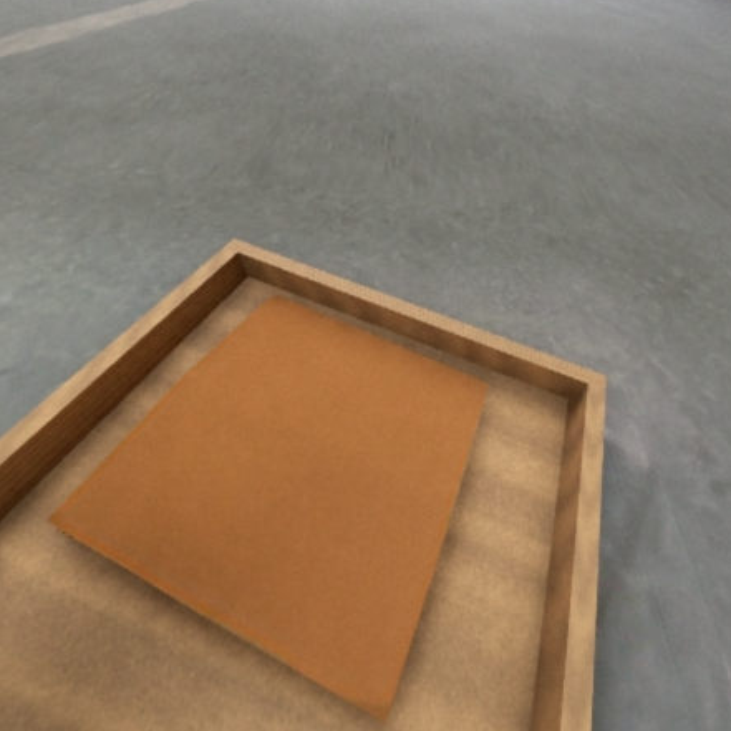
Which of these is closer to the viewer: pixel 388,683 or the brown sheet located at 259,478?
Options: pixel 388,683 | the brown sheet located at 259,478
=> pixel 388,683
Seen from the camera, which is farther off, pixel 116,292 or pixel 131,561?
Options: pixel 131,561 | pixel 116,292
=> pixel 116,292
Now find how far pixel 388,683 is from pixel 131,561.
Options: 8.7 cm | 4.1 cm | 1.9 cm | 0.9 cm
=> 8.7 cm
